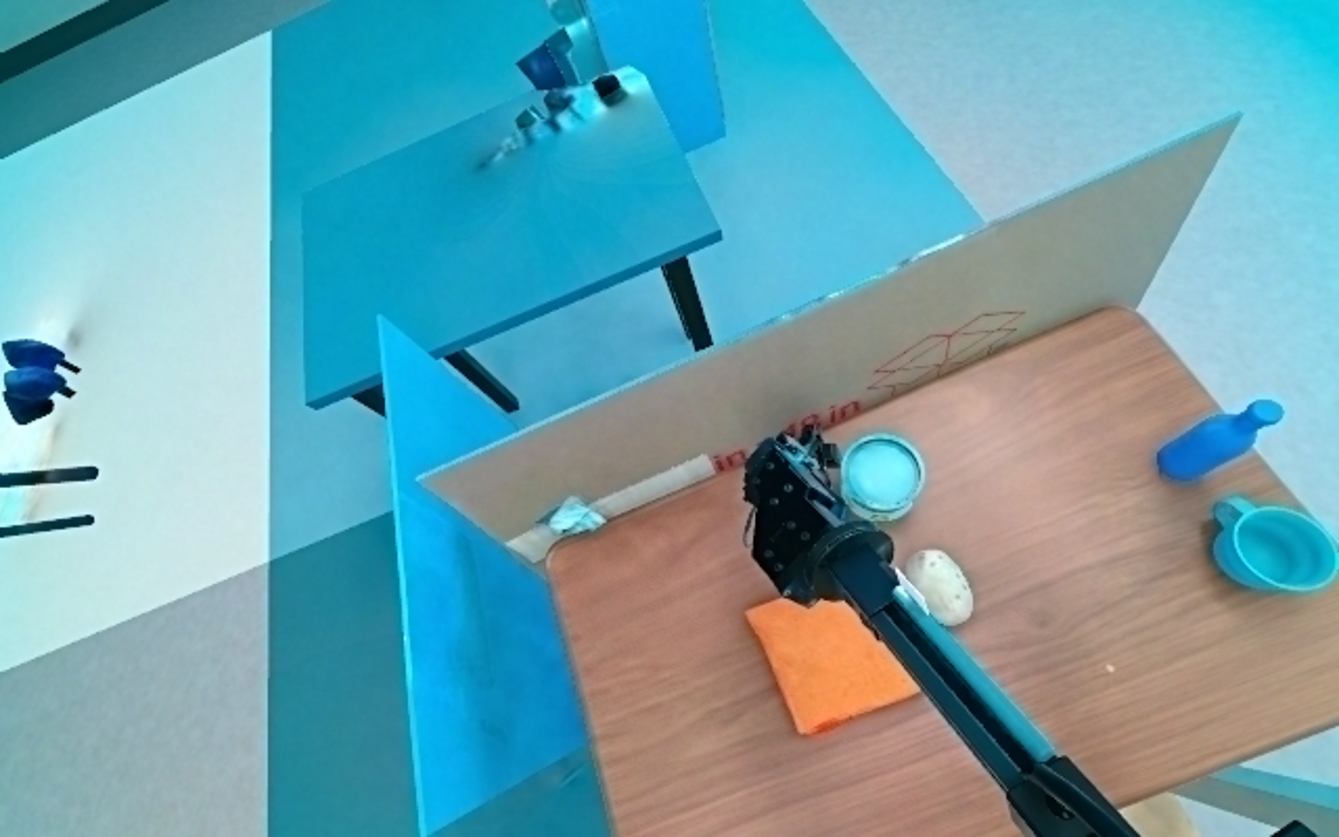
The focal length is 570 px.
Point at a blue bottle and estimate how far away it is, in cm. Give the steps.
Position in the image: (1195, 446)
Edge pixels: (1161, 470), (1280, 406)
Size in pixels = sqrt((1280 - 1161)^2 + (470 - 406)^2) = 135 px
Physical size ≈ 10.3 cm
Distance = focal length * physical size / size in pixels = 570 * 10.3 / 135 = 43.5 cm
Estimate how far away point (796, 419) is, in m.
0.544
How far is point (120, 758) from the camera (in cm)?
135.5
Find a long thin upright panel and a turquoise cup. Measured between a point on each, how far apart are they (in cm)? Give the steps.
Long thin upright panel: at (896, 321), depth ≈ 47.5 cm
Turquoise cup: at (1250, 551), depth ≈ 44.0 cm
Gap across the image ≈ 31.5 cm
Depth gap = 47.5 - 44.0 = 3.5 cm
Straight-line distance = sqrt(gap across the image^2 + depth gap^2) = sqrt(31.5^2 + 3.5^2) = 31.7 cm
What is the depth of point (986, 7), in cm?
169.4
